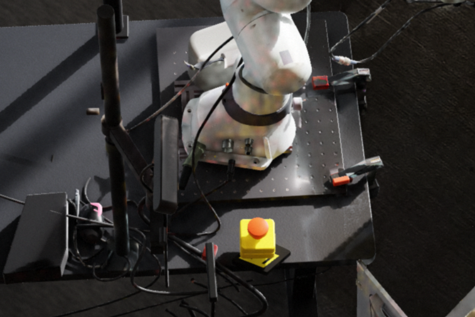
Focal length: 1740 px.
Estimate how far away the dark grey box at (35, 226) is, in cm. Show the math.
True size ≈ 17.1 cm
Opposite edges: (35, 194), (35, 280)
Size in pixels = 280 - 194 = 86 px
Distance = focal length * true size / size in pixels = 1740 * 17.1 / 86 = 346.0 cm
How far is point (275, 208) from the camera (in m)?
3.392
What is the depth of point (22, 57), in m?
3.568
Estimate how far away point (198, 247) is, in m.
3.350
